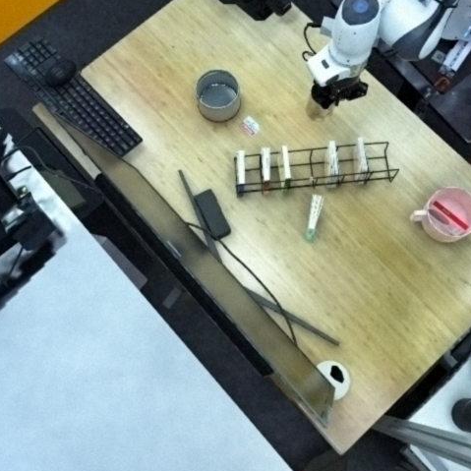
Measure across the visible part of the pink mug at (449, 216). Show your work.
Actual size ≈ 12.6 cm
Edge pixels: (431, 197), (466, 235)
Apparent size = √((466 - 431)² + (235 - 197)²) = 52 px
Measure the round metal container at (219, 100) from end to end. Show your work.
Actual size ≈ 13.9 cm
Edge pixels: (215, 68), (220, 122)
Apparent size = √((220 - 215)² + (122 - 68)²) = 54 px
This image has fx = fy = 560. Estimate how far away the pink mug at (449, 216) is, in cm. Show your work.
Depth = focal length · actual size / apparent size = 560 · 12.6 / 52 = 135.7 cm
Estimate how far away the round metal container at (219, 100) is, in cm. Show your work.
Depth = focal length · actual size / apparent size = 560 · 13.9 / 54 = 144.1 cm
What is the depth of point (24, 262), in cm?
135.0
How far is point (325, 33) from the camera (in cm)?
124.7
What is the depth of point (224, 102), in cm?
151.7
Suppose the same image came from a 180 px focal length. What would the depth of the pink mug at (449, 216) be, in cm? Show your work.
Depth = focal length · actual size / apparent size = 180 · 12.6 / 52 = 43.6 cm
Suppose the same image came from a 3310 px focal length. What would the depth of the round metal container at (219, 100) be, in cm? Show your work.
Depth = focal length · actual size / apparent size = 3310 · 13.9 / 54 = 852.0 cm
